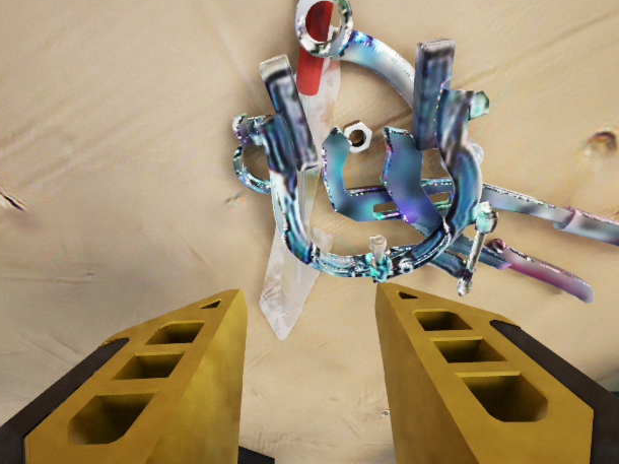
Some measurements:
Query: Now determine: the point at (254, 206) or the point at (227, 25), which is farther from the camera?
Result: The point at (254, 206).
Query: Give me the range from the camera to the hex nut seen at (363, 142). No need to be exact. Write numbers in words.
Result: Fifteen centimetres.
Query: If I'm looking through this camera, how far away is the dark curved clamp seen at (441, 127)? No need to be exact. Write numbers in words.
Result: Twelve centimetres.
